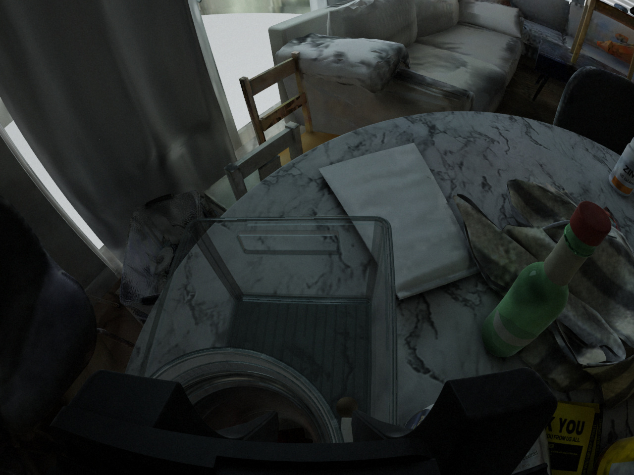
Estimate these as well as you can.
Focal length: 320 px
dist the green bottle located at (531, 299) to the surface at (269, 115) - 111 centimeters
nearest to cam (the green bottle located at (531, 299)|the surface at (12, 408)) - the green bottle located at (531, 299)
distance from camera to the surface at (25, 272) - 71 centimeters
